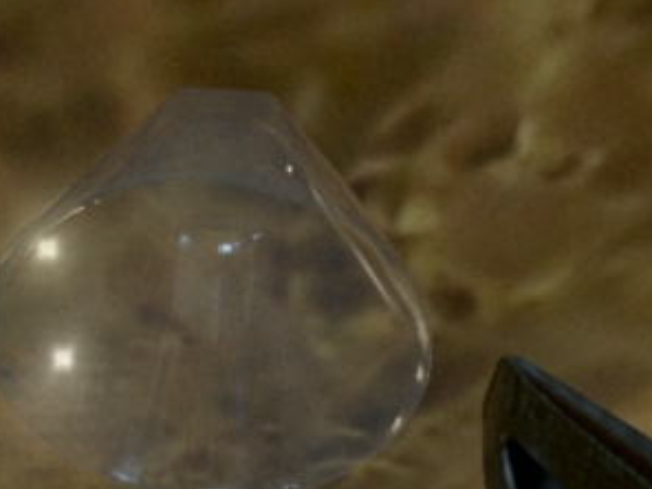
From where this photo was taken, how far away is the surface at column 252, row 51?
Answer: The estimated depth of the surface at column 252, row 51 from the camera is 151 mm.
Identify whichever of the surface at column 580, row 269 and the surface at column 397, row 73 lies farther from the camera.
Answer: Of the two, the surface at column 580, row 269 and the surface at column 397, row 73, the farther is the surface at column 580, row 269.
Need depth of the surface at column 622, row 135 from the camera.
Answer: The camera is separated from the surface at column 622, row 135 by 183 mm.
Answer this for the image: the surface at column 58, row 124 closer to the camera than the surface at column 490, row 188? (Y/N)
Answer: Y
